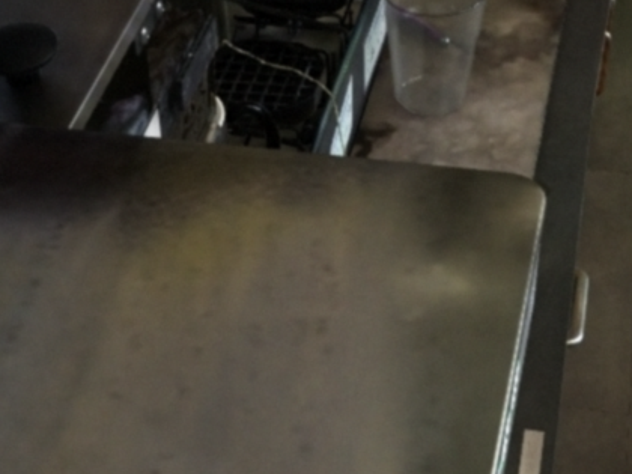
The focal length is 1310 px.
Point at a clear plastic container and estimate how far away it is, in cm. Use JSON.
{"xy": [438, 21], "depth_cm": 114.0}
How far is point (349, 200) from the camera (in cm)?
41.3
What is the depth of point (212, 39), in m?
0.742
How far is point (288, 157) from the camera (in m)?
0.432
